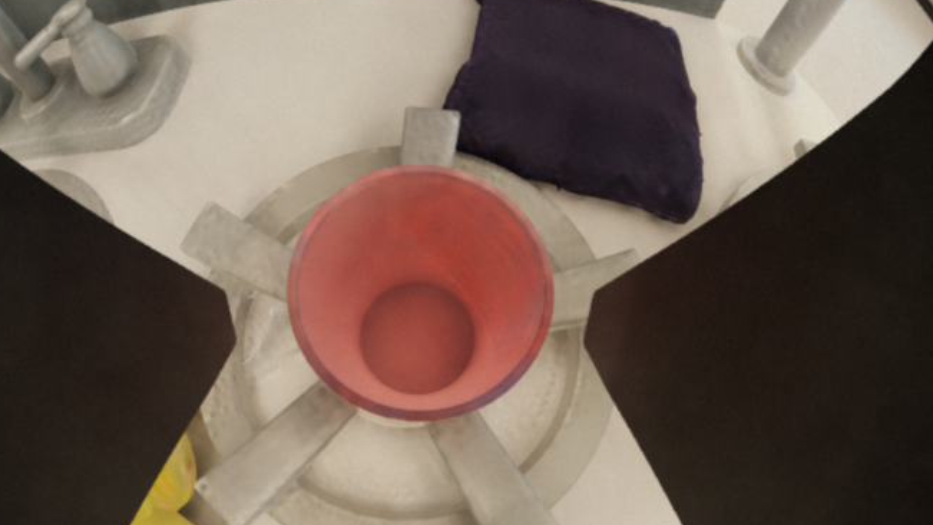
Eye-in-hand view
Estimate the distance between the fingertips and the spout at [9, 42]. The spout at [9, 42] is 208 millimetres away.
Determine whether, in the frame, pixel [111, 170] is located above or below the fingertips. In the frame, pixel [111, 170] is above the fingertips.
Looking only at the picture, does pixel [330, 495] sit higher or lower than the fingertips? Pixel [330, 495] is lower in the picture.
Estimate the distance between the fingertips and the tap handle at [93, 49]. The tap handle at [93, 49] is 170 millimetres away.
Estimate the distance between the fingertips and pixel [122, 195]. Pixel [122, 195] is 145 millimetres away.
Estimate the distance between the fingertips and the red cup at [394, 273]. The red cup at [394, 273] is 36 millimetres away.
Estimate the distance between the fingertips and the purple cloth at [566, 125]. The purple cloth at [566, 125] is 110 millimetres away.
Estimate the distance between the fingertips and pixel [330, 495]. Pixel [330, 495] is 73 millimetres away.
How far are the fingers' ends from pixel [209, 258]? Distance is 71 millimetres.
